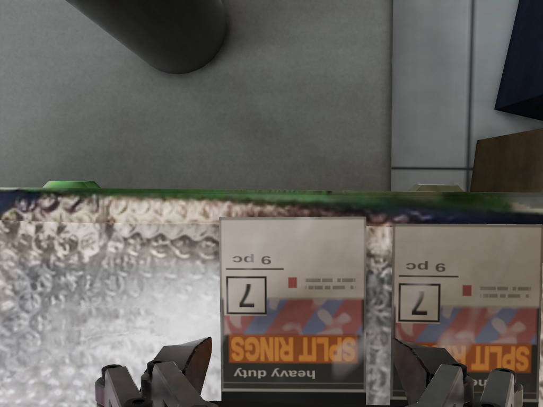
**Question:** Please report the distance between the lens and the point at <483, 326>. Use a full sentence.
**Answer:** From the viewpoint of this photo, the point at <483, 326> is 251 millimeters away.

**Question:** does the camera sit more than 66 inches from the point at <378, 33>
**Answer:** no

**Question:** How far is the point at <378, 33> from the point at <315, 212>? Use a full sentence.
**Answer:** The straight-line distance between the point at <378, 33> and the point at <315, 212> is 513 millimeters.

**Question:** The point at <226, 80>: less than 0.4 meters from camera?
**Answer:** no

